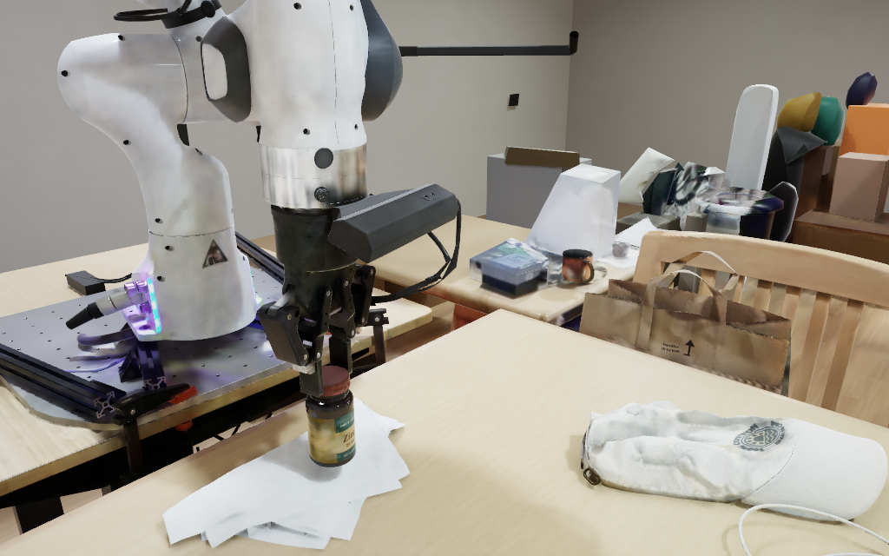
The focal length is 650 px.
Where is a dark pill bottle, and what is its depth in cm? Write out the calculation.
Position in the image: (323, 415)
Edge pixels: (307, 430), (354, 426)
Span in the image = √((354 − 307)² + (430 − 426)²) = 47 px
Physical span ≈ 4.5 cm
Depth = focal length × physical span / span in the image = 650 × 4.5 / 47 = 62.2 cm
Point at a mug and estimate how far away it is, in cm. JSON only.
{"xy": [576, 271], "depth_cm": 212.9}
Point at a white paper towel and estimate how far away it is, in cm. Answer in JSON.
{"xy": [279, 494], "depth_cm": 62.7}
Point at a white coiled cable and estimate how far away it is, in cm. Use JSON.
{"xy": [775, 506], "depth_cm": 59.0}
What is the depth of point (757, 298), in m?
1.118
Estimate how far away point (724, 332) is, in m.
0.901
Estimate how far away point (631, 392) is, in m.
0.839
